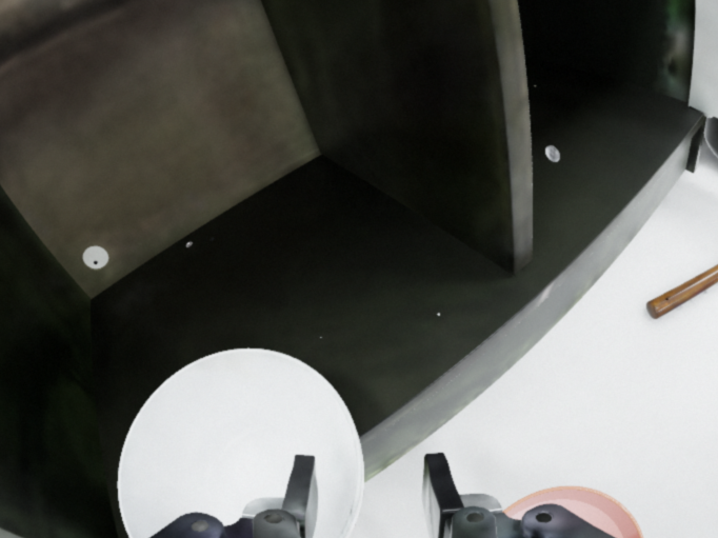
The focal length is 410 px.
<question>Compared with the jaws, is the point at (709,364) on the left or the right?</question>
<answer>right</answer>
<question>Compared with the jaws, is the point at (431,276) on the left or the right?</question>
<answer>right</answer>
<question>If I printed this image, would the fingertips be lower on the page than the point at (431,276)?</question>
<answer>yes</answer>
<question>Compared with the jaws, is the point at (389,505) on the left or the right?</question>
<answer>right</answer>
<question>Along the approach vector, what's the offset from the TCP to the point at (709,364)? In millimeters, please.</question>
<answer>76</answer>
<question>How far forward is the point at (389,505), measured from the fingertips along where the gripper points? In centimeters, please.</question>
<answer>9.2</answer>
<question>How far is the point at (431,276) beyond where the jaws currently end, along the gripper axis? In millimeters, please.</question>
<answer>121</answer>
